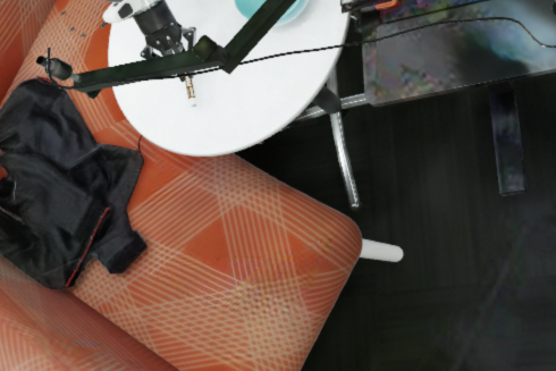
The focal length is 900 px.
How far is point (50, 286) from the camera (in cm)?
220.7
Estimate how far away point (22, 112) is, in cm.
243.1
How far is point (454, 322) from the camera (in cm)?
223.8
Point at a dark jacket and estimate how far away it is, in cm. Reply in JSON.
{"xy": [31, 175], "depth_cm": 233.9}
